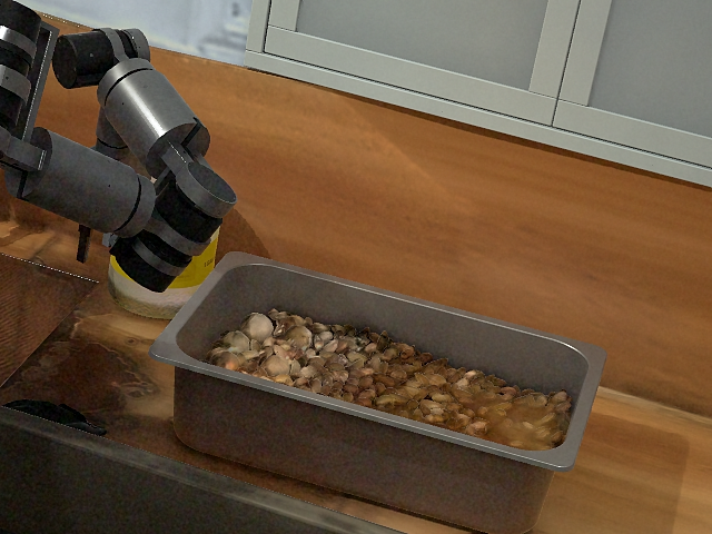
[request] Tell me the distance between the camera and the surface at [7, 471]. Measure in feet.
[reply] 7.3
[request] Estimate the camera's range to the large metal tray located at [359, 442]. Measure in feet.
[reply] 7.2
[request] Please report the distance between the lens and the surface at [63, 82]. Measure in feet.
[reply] 7.3
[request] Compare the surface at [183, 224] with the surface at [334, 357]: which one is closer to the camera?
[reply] surface at [183, 224]
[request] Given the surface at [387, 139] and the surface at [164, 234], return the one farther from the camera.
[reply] surface at [387, 139]
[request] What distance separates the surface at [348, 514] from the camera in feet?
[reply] 7.3
